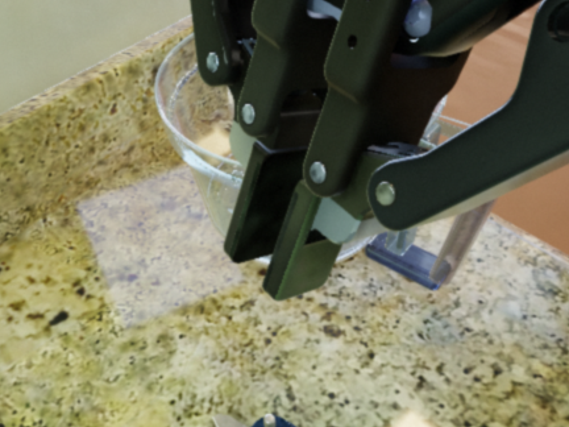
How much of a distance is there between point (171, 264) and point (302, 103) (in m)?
0.361

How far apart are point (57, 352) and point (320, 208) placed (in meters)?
0.362

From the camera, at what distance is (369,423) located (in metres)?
0.391

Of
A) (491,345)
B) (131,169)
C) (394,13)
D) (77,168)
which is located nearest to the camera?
(394,13)

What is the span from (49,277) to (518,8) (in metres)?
0.455

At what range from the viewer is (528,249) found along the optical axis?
0.496m

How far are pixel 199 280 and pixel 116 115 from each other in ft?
0.591

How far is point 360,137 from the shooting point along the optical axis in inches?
4.98

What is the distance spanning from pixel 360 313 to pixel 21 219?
31.4 centimetres

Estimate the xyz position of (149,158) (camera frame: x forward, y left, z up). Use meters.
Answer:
(0.589, 0.138, 0.055)

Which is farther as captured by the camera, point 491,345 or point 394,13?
point 491,345

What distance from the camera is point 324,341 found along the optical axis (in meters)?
0.437

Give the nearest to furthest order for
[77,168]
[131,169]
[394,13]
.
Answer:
1. [394,13]
2. [77,168]
3. [131,169]

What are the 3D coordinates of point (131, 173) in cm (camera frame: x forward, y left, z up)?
(57.5, 15.3, 3.9)

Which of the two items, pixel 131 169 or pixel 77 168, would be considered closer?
pixel 77 168

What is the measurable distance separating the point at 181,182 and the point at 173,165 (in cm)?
2.7

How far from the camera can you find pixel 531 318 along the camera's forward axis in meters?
0.448

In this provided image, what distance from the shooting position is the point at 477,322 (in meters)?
0.447

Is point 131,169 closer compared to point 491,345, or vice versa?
point 491,345

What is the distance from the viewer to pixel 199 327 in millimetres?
448

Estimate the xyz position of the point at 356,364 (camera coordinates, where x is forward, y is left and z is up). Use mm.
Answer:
(423, -53, -113)

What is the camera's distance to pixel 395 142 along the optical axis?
141mm

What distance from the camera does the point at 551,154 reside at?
0.097 metres
